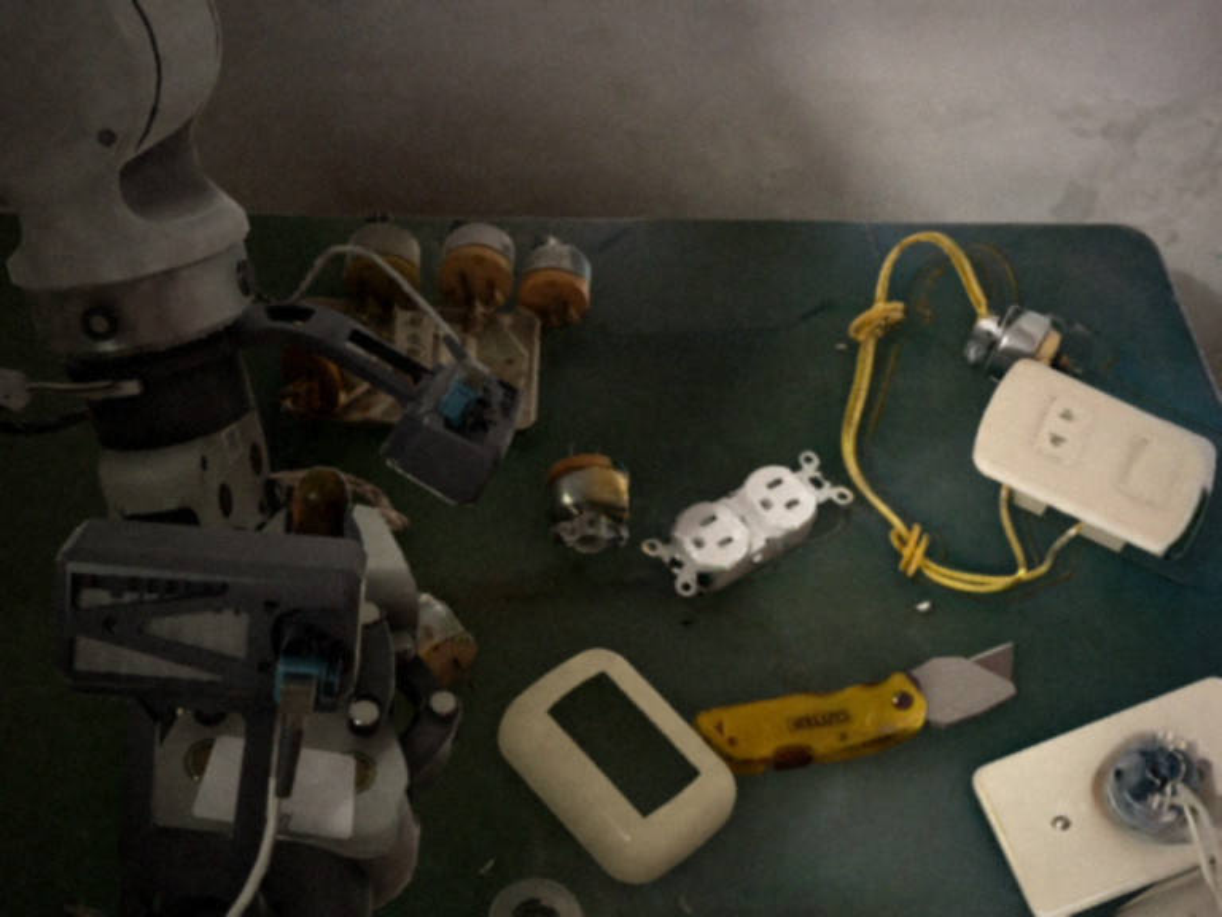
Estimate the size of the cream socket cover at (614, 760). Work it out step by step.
Actual size ≈ 9.2 cm
Edges: (541, 678), (693, 849)
Size in pixels = √((693 − 541)² + (849 − 678)²) = 229 px
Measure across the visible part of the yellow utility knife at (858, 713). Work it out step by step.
Actual size ≈ 2.9 cm
Edges: (852, 686), (867, 754)
Size in pixels = √((867 − 852)² + (754 − 686)²) = 70 px
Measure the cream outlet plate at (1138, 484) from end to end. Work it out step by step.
Actual size ≈ 11.0 cm
Edges: (984, 414), (1203, 514)
Size in pixels = √((1203 − 984)² + (514 − 414)²) = 241 px
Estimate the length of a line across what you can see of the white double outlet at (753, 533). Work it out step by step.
Actual size ≈ 3.6 cm
Edges: (730, 492), (769, 560)
Size in pixels = √((769 − 730)² + (560 − 492)²) = 78 px
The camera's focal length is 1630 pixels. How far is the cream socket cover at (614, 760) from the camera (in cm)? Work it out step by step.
Distance from the camera = focal length × actual size / size in pixels = 1630 × 9.2 / 229 = 65.5 cm
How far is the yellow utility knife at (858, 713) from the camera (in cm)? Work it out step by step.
Distance from the camera = focal length × actual size / size in pixels = 1630 × 2.9 / 70 = 67.5 cm
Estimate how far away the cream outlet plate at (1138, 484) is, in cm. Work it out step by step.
Distance from the camera = focal length × actual size / size in pixels = 1630 × 11.0 / 241 = 74.4 cm
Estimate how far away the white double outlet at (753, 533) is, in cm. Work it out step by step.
Distance from the camera = focal length × actual size / size in pixels = 1630 × 3.6 / 78 = 75.2 cm
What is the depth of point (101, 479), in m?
0.563
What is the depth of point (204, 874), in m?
0.386
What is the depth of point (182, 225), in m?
0.539
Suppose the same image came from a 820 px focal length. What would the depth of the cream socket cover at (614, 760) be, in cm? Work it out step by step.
Distance from the camera = focal length × actual size / size in pixels = 820 × 9.2 / 229 = 32.9 cm
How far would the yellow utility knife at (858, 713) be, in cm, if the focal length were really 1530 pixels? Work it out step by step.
Distance from the camera = focal length × actual size / size in pixels = 1530 × 2.9 / 70 = 63.4 cm
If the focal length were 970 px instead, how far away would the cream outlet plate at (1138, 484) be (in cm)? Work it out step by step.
Distance from the camera = focal length × actual size / size in pixels = 970 × 11.0 / 241 = 44.3 cm
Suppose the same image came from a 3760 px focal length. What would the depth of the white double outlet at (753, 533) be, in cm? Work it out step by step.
Distance from the camera = focal length × actual size / size in pixels = 3760 × 3.6 / 78 = 173.5 cm
